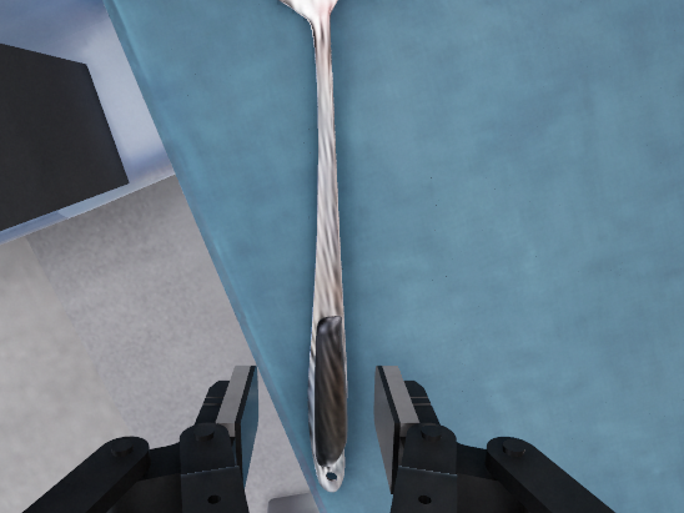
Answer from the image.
Operator: If I'm looking through this camera, how far away is the spot at pixel column 336, row 331 in mm? Just the number.
Robot: 229
Operator: What is the distance between the camera and the spot at pixel column 129, row 508 in mm? Just the number.
Robot: 121
Operator: Find the depth of the spot at pixel column 328, row 481. Measure in mm. Just the number.
Robot: 256
Operator: Kindly provide the distance between the spot at pixel column 326, row 8 and the spot at pixel column 129, row 508. Measure in mm. Just the number.
Robot: 180
Operator: Please determine how far apart the spot at pixel column 117, row 458 and the spot at pixel column 336, row 331 are. Measure in mm. Just the number.
Robot: 120
Operator: Estimate the camera's range to the spot at pixel column 497, row 488. Measure in mm. Just the number.
Robot: 125
Operator: Compare the depth of the spot at pixel column 326, row 8 and the spot at pixel column 139, row 443; which is closer to the camera?
Robot: spot at pixel column 139, row 443
